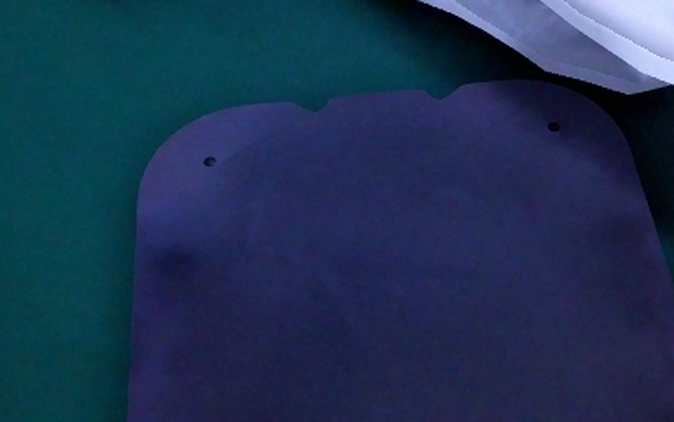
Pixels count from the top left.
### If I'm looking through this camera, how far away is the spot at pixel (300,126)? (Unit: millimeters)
157 millimeters

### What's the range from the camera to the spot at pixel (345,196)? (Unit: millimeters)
148 millimeters

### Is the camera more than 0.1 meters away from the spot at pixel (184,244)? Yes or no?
yes

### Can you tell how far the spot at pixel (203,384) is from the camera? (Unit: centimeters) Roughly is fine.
13 centimeters

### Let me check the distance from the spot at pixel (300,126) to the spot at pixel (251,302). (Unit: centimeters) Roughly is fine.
3 centimeters

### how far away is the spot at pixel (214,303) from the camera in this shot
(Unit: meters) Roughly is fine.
0.14 meters

